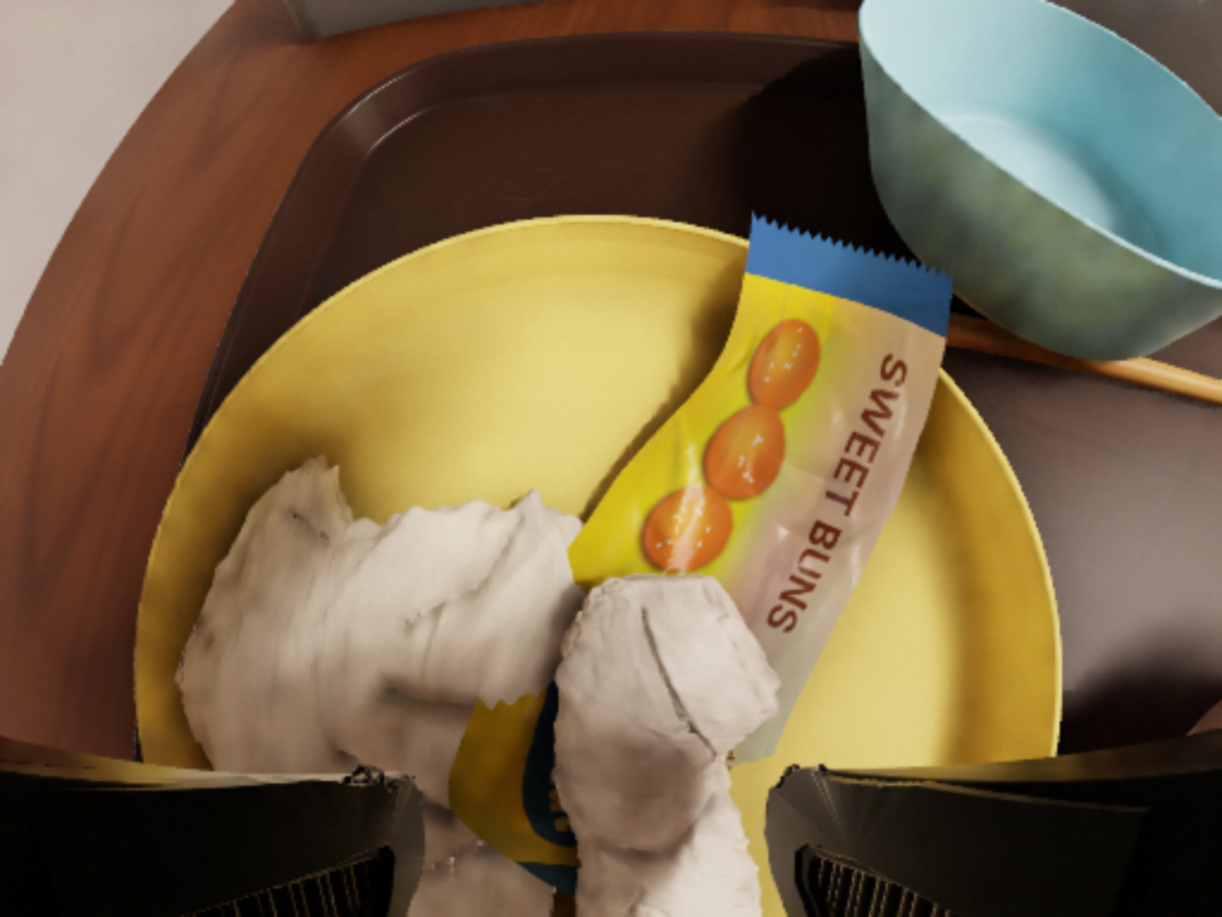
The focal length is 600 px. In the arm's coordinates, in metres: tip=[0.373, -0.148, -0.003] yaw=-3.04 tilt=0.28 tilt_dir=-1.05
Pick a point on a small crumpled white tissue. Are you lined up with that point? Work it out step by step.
Small crumpled white tissue: at (659, 736)
Spot straight below the gripper: (619, 799)
Offset right in the picture ≈ 0.006 m
Offset up in the picture ≈ 0.010 m
Picture right, in the arm's axes = (cos(yaw), sin(yaw)) = (cos(-3.04), sin(-3.04)) = (-0.995, -0.101)
Picture up, in the arm's axes = (-sin(yaw), cos(yaw)) = (0.101, -0.995)
Move = offset right × picture right + offset up × picture up = 0.006 × (-0.995, -0.101) + 0.010 × (0.101, -0.995) = (-0.005, -0.011) m
New position = tip + move = (0.373, -0.148) + (-0.005, -0.011) = (0.368, -0.159) m
Distance to move = √((-0.005)² + (-0.011)²) = 0.012 m
Lined up (within 0.02 m)? 0.012 < 0.02, so yes
